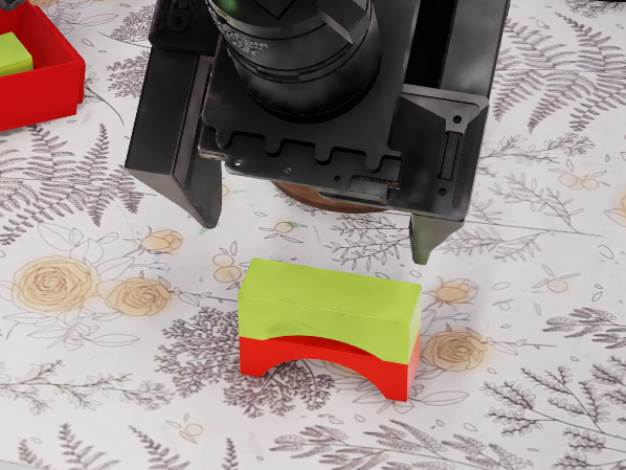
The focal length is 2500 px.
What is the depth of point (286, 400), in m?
1.096
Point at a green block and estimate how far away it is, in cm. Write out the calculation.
Position in the image: (341, 298)
Endpoints: (237, 295), (420, 325)
Span in pixels = √((420 − 237)² + (325 − 295)²) = 185 px
Physical span ≈ 8.0 cm
Distance from the camera = focal length × physical span ÷ span in pixels = 2500 × 8.0 ÷ 185 = 108.1 cm
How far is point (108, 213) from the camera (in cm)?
119.4
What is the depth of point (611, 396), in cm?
109.2
